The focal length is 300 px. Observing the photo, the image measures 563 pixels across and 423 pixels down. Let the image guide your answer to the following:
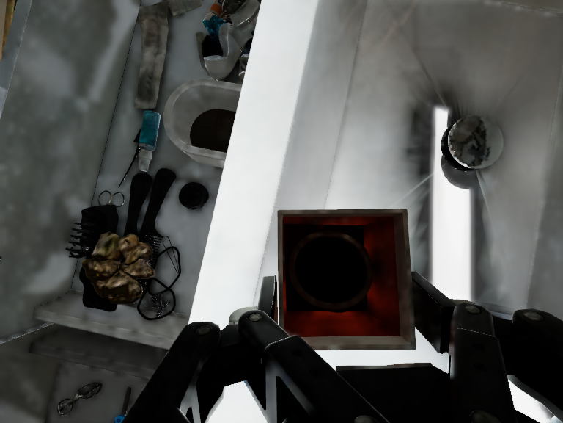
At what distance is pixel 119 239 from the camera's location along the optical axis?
1.605 feet

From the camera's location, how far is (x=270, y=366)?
0.092 m

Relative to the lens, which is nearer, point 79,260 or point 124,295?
point 124,295

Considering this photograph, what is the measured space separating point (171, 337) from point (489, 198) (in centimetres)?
47.8

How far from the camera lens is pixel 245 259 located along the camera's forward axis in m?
0.254

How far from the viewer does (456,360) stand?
8.3cm

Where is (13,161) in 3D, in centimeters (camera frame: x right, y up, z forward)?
(-33.4, 6.3, 37.4)

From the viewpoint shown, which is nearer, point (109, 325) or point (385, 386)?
point (385, 386)

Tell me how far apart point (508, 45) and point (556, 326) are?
439mm

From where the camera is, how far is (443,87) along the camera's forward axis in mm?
393

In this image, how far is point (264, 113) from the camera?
263 mm

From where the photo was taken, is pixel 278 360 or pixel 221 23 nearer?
pixel 278 360

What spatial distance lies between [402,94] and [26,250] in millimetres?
553

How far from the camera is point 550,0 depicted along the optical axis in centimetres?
38.5

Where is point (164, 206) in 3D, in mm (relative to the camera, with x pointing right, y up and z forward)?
(-204, 8, 525)

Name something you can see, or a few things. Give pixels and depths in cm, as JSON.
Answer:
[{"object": "black comb", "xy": [135, 194], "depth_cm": 51.8}, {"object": "gold brown scrunchie", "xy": [119, 281], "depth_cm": 46.0}, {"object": "long flat strip", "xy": [148, 83], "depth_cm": 52.7}]

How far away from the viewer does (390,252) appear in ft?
0.549

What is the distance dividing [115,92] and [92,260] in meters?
0.296
